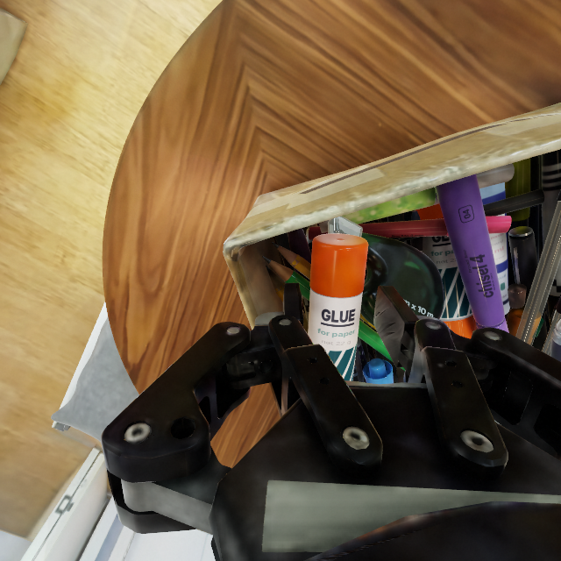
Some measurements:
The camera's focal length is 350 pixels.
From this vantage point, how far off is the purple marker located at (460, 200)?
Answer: 6.4in
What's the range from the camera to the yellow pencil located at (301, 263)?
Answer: 7.2in
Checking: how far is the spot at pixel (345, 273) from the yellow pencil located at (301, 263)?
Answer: 1.2in
